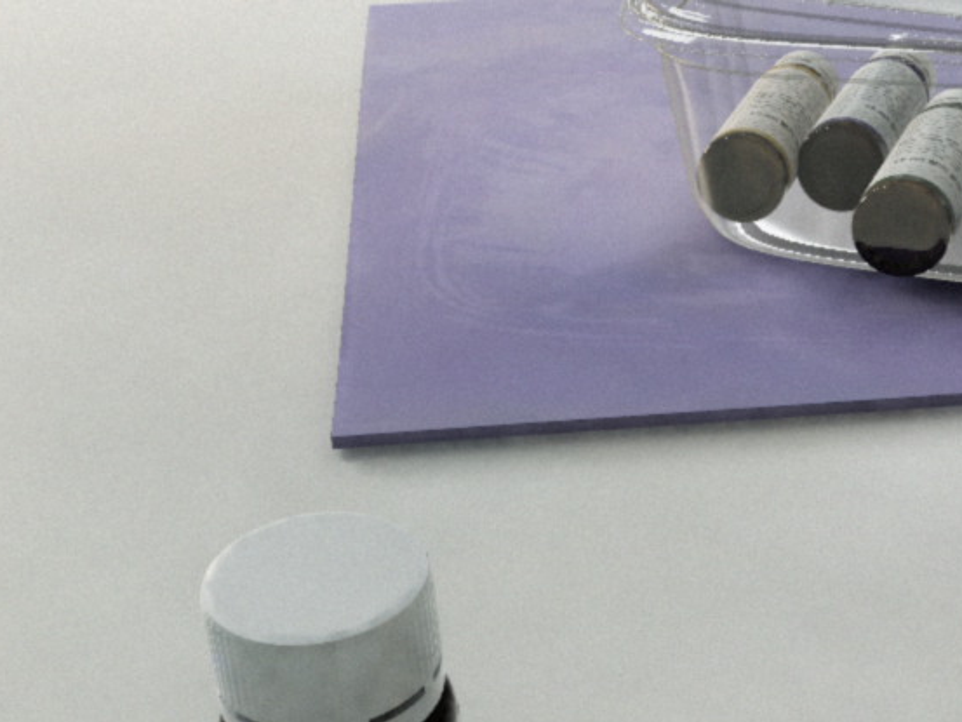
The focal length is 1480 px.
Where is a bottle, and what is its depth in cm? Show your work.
Position in the image: (895, 261)
Edge pixels: (865, 260), (942, 256)
Apparent span = √((942 − 865)² + (260 − 256)²) = 77 px
True span ≈ 1.8 cm
Depth = focal length × true span / apparent span = 1480 × 1.8 / 77 = 34.6 cm
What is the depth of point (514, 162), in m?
0.431
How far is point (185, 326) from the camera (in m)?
0.353
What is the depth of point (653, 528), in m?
0.279
